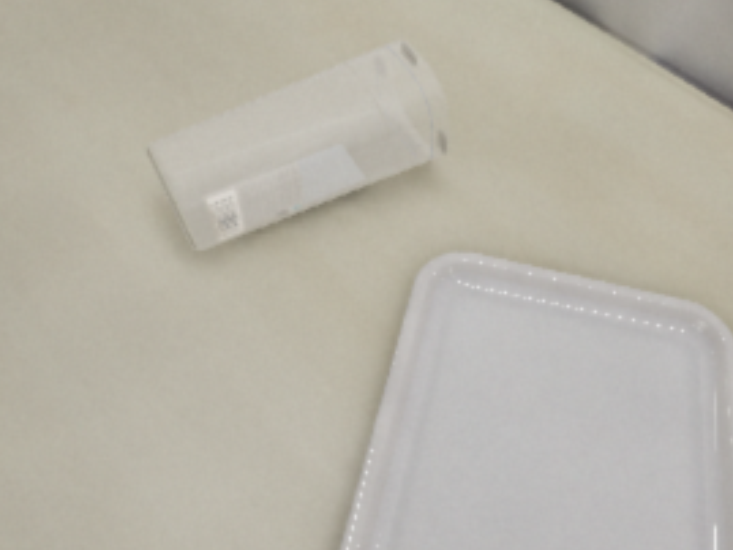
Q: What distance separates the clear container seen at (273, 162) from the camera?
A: 16.0 inches.
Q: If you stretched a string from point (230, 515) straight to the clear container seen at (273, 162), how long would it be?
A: 7.2 inches.
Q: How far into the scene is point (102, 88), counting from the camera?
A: 20.8 inches.
